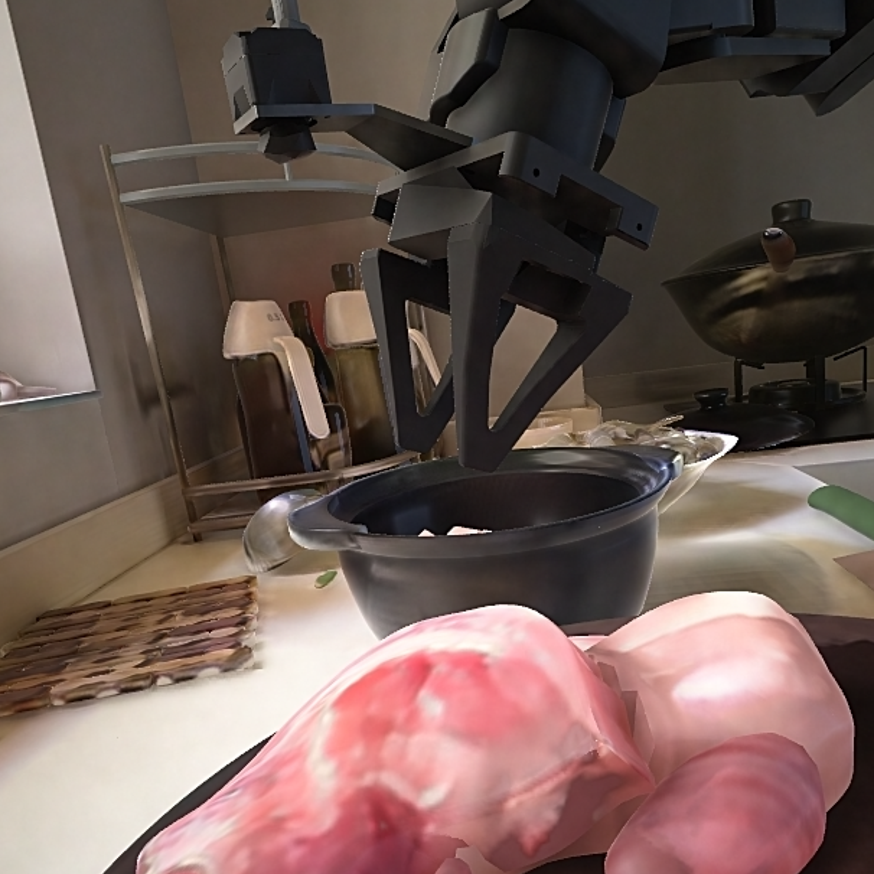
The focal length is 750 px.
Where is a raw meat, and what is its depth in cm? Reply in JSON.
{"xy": [720, 763], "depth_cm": 16.7}
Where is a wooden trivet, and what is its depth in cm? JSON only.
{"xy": [179, 618], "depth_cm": 46.8}
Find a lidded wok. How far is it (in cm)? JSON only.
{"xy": [828, 306], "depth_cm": 88.0}
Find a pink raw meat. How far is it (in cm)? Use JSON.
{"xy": [457, 750], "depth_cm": 17.3}
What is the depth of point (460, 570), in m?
0.320
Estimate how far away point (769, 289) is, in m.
0.882
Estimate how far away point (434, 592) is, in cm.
32.6
